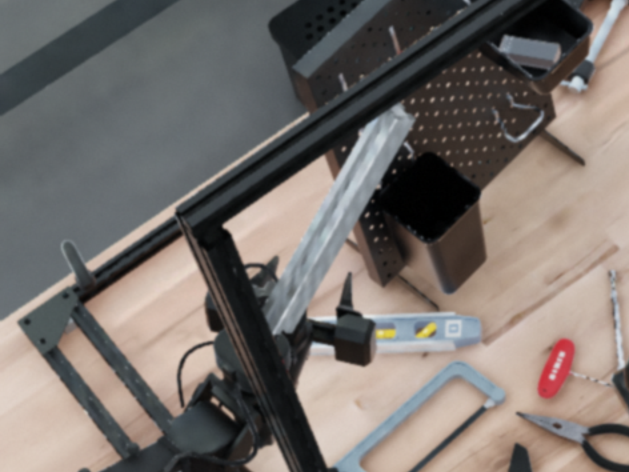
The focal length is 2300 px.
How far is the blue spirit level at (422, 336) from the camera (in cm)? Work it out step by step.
Physical span ~ 4.5 cm
Opposite edges: (422, 313), (423, 351)
Apparent span = sqrt((423 - 422)**2 + (351 - 313)**2) = 38 px
Distance = focal length * physical span / apparent span = 2300 * 4.5 / 38 = 272.4 cm
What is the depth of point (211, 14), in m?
3.878
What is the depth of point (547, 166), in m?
2.764
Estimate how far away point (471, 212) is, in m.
2.540
